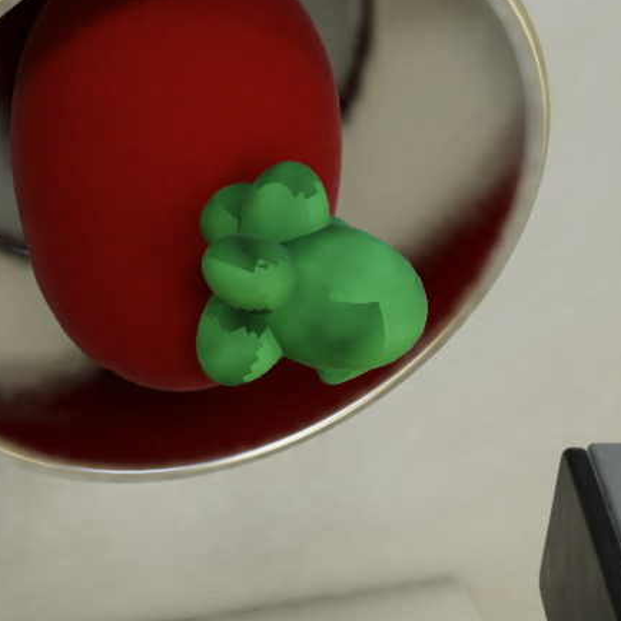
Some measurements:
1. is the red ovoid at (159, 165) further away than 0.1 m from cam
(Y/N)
Y
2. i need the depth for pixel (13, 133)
About 0.240 m
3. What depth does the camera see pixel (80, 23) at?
About 0.222 m
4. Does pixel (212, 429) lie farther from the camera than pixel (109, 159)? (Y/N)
Y
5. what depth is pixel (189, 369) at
About 0.253 m
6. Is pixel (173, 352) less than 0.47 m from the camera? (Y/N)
Y
